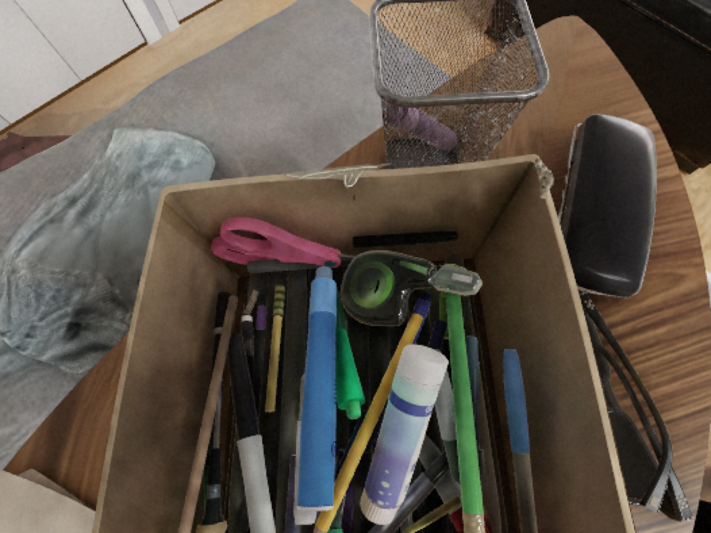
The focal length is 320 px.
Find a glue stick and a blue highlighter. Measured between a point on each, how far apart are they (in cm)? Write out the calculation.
Glue stick: at (387, 474), depth: about 15.9 cm
Blue highlighter: at (312, 463), depth: about 14.9 cm
Difference in the image plane: about 3.7 cm
Depth difference = 15.9 - 14.9 = 1.0 cm
Straight-line distance = sqrt(difference in the image plane^2 + depth difference^2) = sqrt(3.7^2 + 1.0^2) = 3.8 cm
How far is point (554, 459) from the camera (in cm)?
15.8
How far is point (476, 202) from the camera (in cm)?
19.2
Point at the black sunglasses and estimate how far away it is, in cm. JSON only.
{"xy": [640, 484], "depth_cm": 20.7}
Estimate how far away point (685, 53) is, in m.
1.147
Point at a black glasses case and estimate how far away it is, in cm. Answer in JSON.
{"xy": [615, 145], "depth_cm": 25.1}
